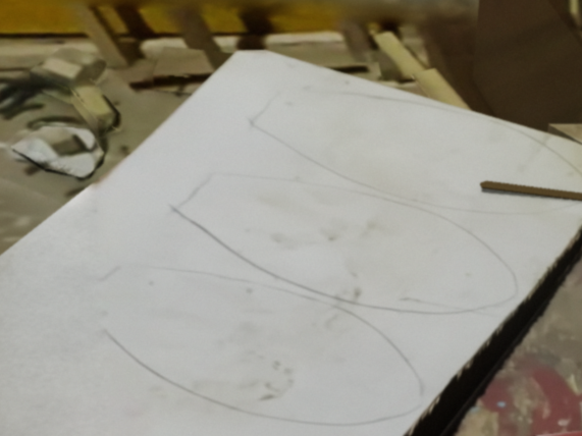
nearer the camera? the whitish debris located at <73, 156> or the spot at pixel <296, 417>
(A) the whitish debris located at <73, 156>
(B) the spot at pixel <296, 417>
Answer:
(B)
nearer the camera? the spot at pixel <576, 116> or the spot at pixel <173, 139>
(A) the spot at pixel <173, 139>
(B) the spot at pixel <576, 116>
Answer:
(A)
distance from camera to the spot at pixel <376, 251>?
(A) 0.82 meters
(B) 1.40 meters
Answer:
(B)
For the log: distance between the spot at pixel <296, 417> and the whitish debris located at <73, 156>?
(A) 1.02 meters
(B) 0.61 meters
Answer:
(A)
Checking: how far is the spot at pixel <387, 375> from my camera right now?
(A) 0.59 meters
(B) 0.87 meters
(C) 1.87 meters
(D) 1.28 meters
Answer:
(D)
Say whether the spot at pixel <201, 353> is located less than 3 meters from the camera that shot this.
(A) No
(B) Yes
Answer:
(B)
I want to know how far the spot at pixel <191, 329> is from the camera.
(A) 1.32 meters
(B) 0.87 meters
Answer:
(A)
